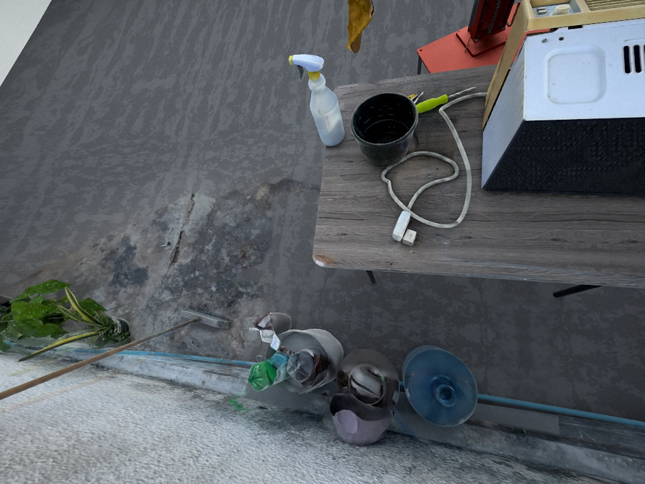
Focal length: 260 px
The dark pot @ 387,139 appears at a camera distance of 784 millimeters.
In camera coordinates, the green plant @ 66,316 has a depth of 1442 millimeters.
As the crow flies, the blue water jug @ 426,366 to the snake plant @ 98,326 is 1734 millimeters.
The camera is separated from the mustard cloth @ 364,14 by 598 millimeters.
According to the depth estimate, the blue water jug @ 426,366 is 913 millimeters from the camera.
